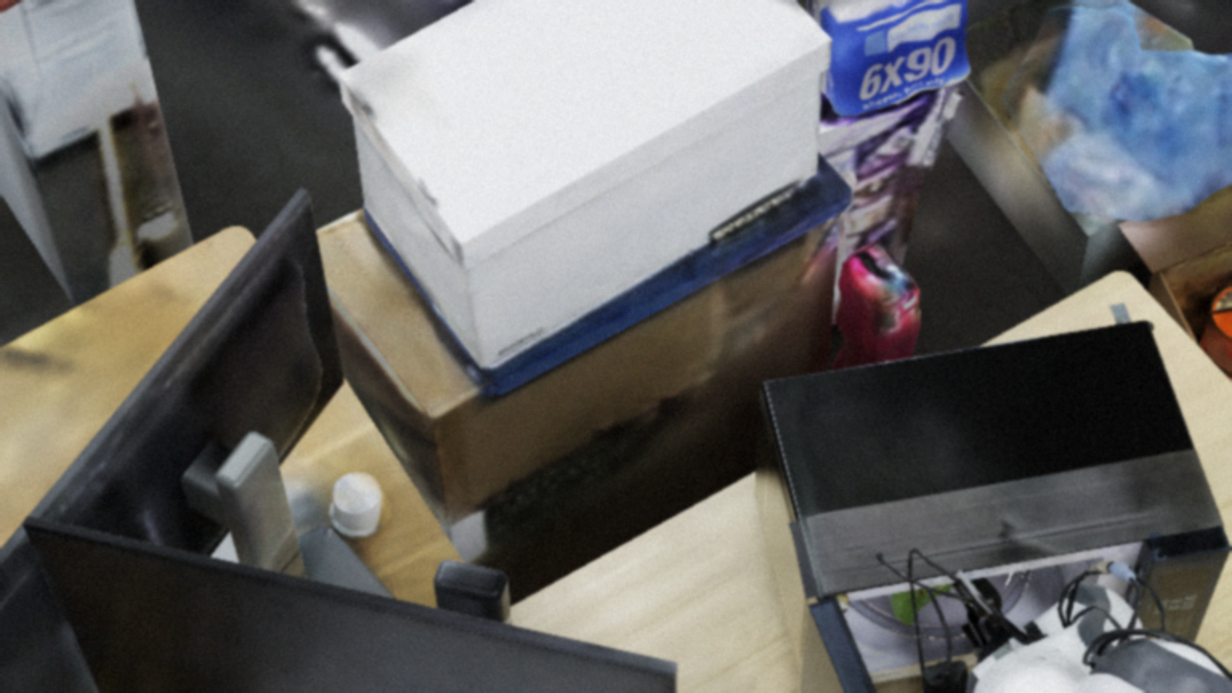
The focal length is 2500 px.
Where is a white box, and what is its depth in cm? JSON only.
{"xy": [507, 116], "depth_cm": 280.3}
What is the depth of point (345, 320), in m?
3.05
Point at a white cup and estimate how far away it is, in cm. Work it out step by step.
Pixel: (361, 494)
Endpoints: (342, 476), (372, 535)
Size in pixels = sqrt((372 - 342)**2 + (535 - 476)**2) = 66 px
Actual size ~ 7.4 cm
Depth = focal length * actual size / size in pixels = 2500 * 7.4 / 66 = 280.3 cm
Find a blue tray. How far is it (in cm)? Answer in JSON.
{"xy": [607, 315], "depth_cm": 294.6}
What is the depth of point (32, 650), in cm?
235.7
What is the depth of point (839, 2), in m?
3.23
